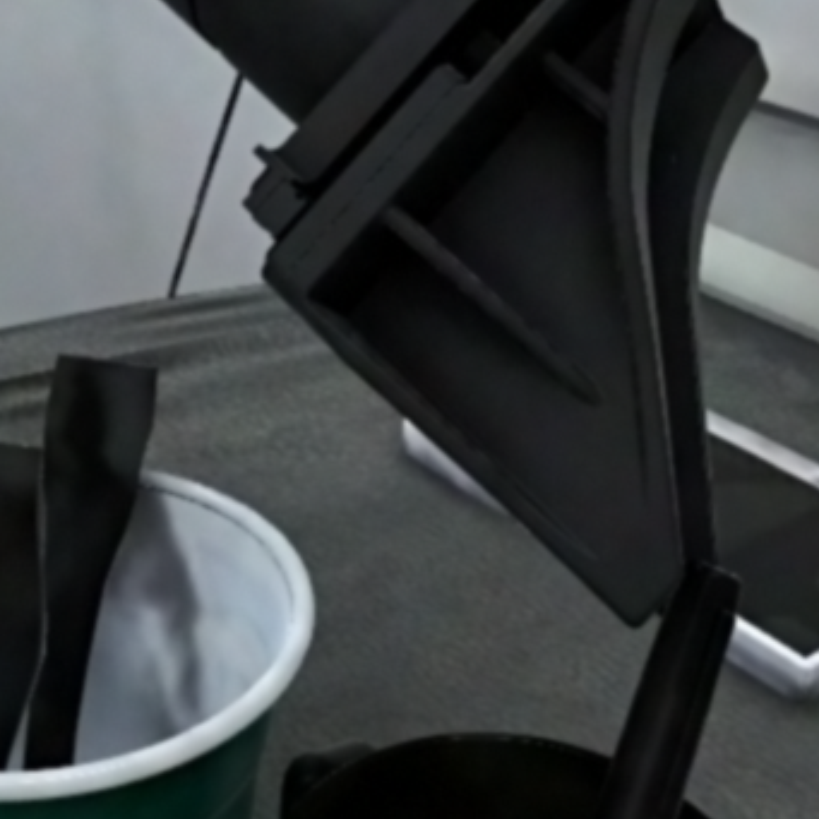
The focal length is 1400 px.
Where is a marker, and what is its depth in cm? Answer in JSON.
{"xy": [688, 688], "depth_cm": 23.4}
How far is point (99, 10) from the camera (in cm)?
127.0
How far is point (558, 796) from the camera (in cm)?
25.3
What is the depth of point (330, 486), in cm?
53.5
